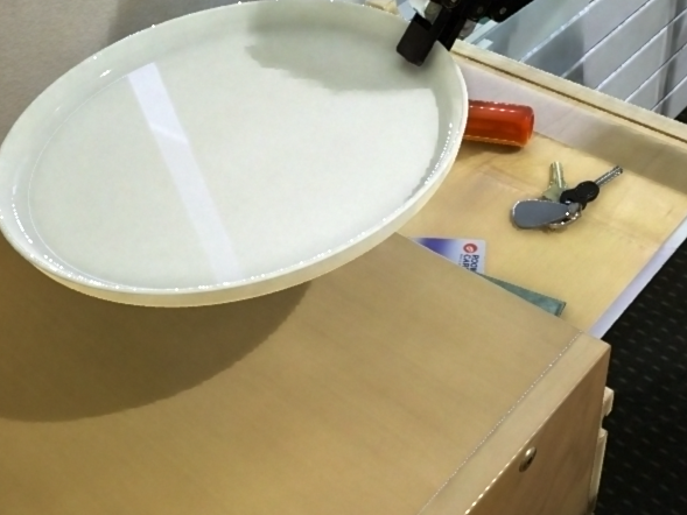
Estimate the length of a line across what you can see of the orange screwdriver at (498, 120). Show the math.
True size ≈ 3.0 cm
Opposite edges: (496, 143), (501, 102)
Size in pixels = √((501 − 496)² + (143 − 102)²) = 41 px
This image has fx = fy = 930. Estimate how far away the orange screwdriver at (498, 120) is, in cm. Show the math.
Distance from the camera = focal length × true size / size in pixels = 930 × 3.0 / 41 = 68.0 cm
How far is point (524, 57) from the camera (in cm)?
108.2
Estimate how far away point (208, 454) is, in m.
0.474
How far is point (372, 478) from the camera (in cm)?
45.7
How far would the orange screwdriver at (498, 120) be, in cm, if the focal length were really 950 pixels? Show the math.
Distance from the camera = focal length × true size / size in pixels = 950 × 3.0 / 41 = 69.5 cm
